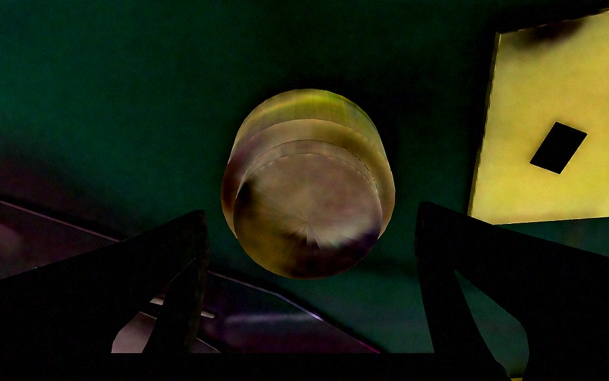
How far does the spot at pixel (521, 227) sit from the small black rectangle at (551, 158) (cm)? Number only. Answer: 3.1
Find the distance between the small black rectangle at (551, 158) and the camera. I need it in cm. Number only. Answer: 15.7
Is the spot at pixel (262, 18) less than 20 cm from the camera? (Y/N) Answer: Y
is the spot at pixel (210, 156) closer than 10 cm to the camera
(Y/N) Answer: N
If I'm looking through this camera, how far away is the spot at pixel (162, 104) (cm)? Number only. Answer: 15.6
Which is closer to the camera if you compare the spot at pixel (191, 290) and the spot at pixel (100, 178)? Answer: spot at pixel (191, 290)
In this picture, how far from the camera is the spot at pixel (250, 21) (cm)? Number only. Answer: 14.3
